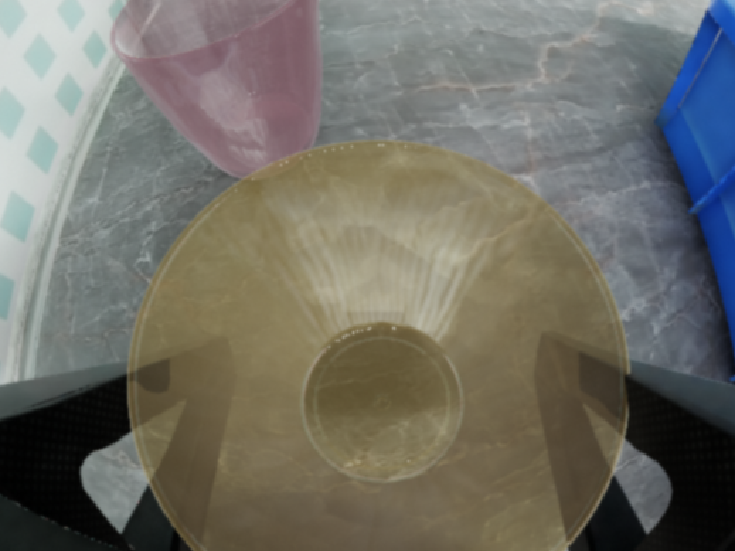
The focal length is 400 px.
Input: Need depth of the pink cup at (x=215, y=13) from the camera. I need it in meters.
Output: 0.157m
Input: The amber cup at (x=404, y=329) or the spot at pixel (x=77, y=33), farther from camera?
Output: the spot at pixel (x=77, y=33)
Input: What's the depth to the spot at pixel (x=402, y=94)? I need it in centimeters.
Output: 20.4cm
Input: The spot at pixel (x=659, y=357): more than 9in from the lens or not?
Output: no
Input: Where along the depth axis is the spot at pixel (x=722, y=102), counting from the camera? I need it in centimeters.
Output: 13.1cm
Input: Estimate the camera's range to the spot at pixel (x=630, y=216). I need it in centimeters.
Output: 17.3cm
